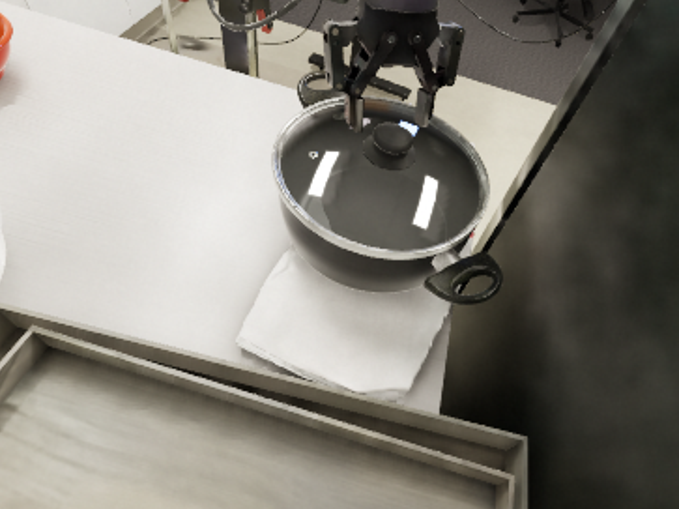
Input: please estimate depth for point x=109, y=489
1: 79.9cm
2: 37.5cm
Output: 2
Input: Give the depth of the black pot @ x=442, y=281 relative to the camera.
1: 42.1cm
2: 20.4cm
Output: 1
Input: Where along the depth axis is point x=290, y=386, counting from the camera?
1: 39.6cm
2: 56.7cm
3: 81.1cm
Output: 1
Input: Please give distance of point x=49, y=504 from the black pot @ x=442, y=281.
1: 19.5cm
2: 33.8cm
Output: 2
